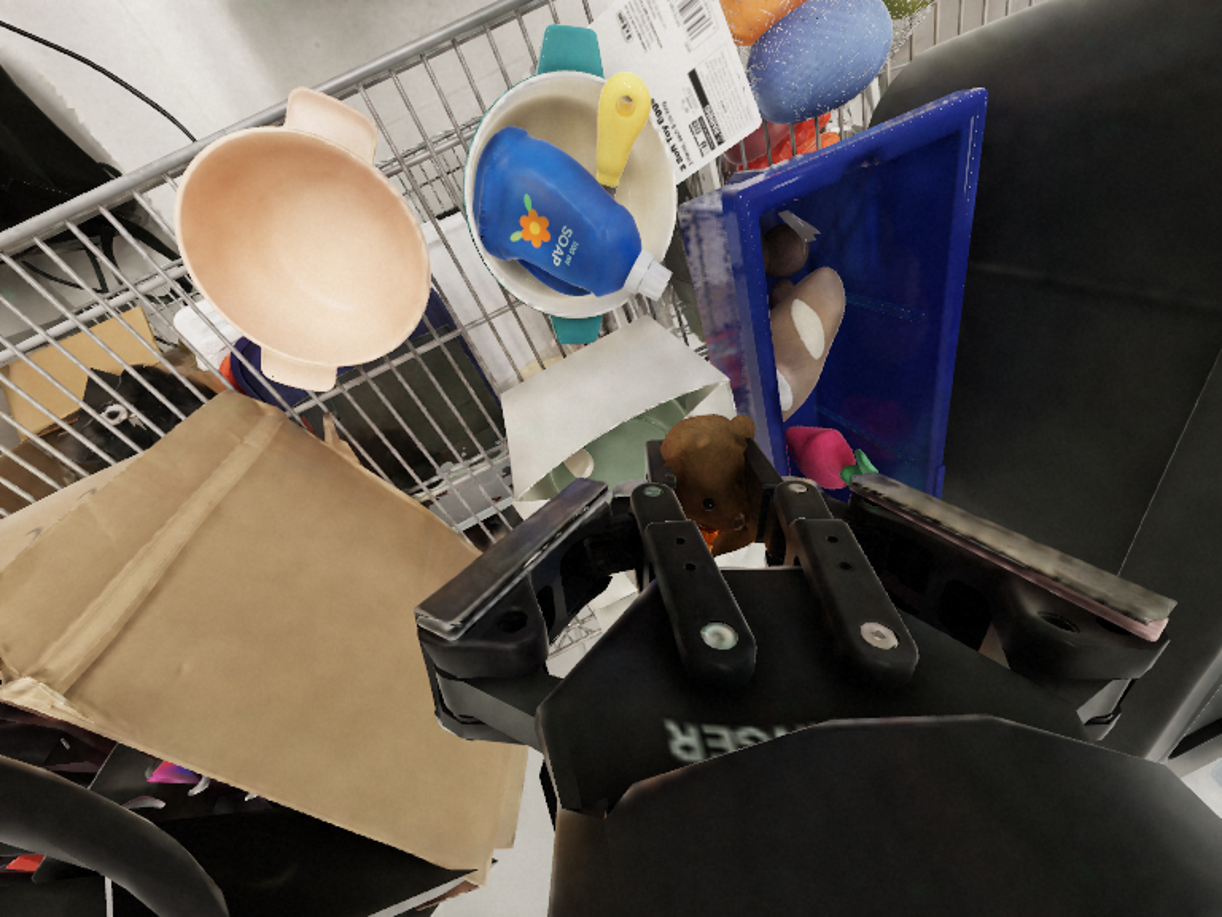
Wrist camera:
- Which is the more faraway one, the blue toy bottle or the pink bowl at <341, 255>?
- the pink bowl
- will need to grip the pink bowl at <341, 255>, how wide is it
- 12.0 cm
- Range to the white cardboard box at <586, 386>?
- 31.3 cm
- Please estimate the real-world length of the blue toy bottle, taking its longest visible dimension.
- 12.3 cm
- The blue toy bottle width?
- 7.3 cm
